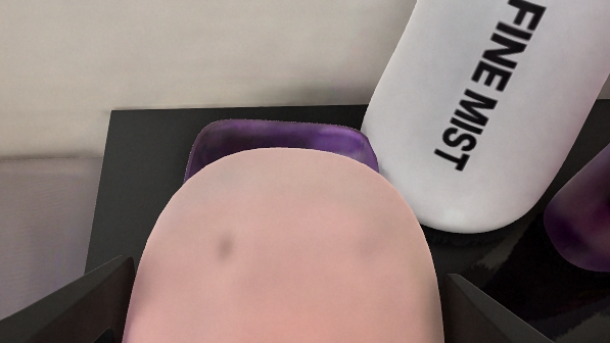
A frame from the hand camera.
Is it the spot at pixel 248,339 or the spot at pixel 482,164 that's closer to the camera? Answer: The spot at pixel 248,339.
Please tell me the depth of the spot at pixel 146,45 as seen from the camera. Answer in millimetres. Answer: Approximately 224 millimeters.
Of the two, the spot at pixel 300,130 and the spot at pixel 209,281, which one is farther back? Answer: The spot at pixel 300,130.
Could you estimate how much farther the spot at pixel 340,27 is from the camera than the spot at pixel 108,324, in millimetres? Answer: Approximately 127 millimeters.
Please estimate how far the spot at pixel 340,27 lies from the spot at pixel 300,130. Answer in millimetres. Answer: Approximately 46 millimeters.
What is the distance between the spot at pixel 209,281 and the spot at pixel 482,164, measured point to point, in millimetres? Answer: Approximately 119 millimeters.
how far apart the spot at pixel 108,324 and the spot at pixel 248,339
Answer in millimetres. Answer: Approximately 25 millimeters.
